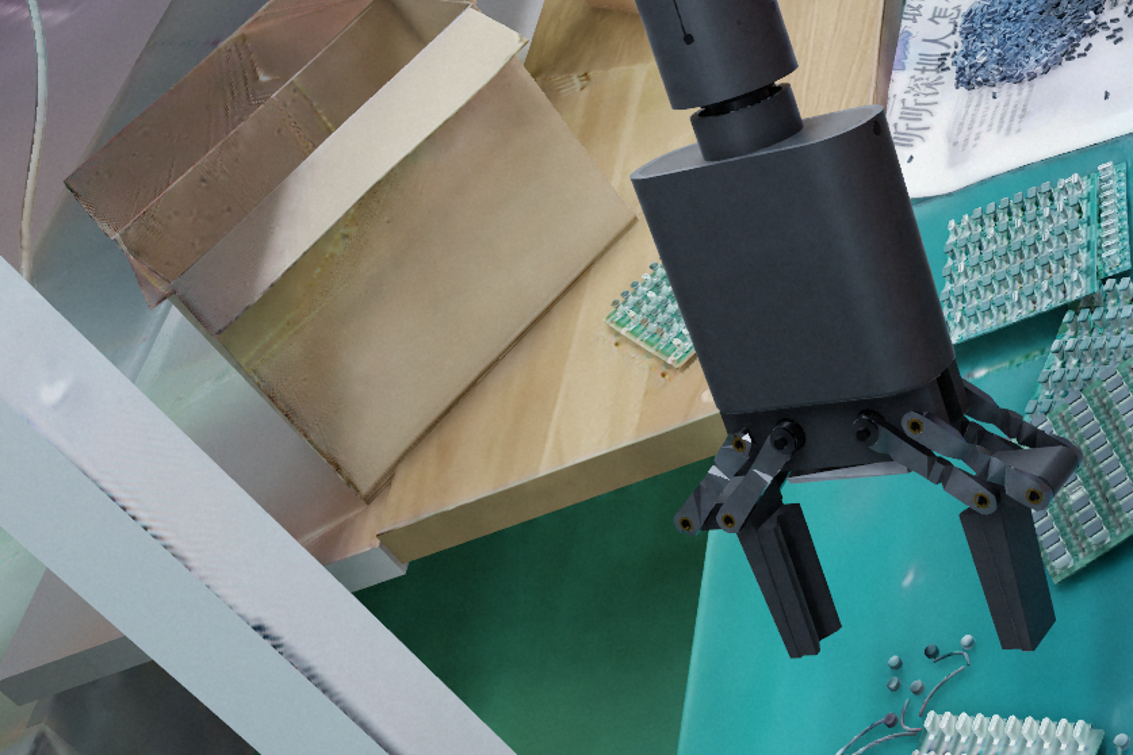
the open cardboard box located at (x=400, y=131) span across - 23.3 cm
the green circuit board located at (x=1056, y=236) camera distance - 94.9 cm
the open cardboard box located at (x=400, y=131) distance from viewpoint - 105.3 cm
